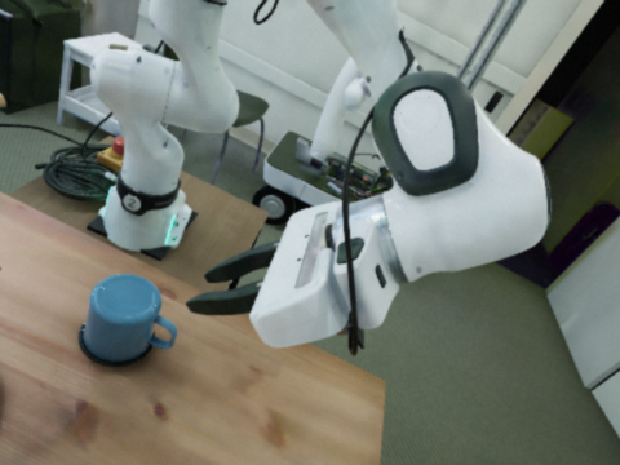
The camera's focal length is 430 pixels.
For this image, determine the depth of the dark chair at (249, 113). Tell me briefly.
The depth is 216 centimetres.
Checking: how far is pixel (301, 149) from my camera right now? Tell me briefly.
About 210 centimetres from the camera.
Give the depth of pixel (235, 448) relative to the camera. Tell me briefly.
50 centimetres, roughly.
Need the camera-distance difference: pixel (216, 184) minus the blue mug at (125, 332). Tell me briefly.
Pixel (216, 184) is farther by 182 centimetres.
Tell me the distance from the viewpoint to pixel (150, 194). Tell me briefly.
Looks like 83 centimetres.
